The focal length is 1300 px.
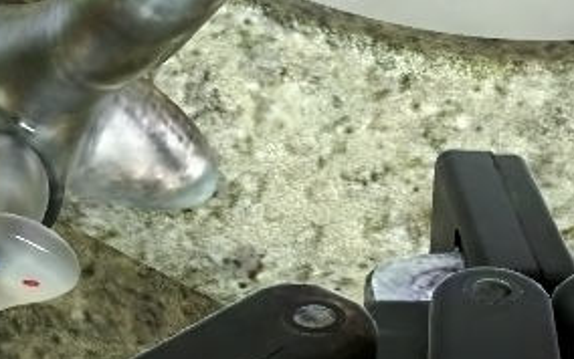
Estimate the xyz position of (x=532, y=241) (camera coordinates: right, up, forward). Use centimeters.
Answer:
(2.8, -0.7, 14.6)

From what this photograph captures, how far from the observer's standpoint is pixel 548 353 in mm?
118

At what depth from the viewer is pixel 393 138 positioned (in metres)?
0.443

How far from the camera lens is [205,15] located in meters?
0.317

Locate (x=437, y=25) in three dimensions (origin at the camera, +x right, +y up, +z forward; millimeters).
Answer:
(56, 57, 481)

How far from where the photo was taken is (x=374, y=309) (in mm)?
137

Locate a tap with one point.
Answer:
(110, 115)

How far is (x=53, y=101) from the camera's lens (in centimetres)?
35.2

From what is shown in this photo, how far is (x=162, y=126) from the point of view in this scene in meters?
0.424

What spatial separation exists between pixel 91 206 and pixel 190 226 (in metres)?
0.036

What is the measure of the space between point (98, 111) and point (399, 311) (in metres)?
0.240

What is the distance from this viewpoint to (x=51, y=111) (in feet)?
1.169

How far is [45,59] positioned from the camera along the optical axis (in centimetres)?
34.2
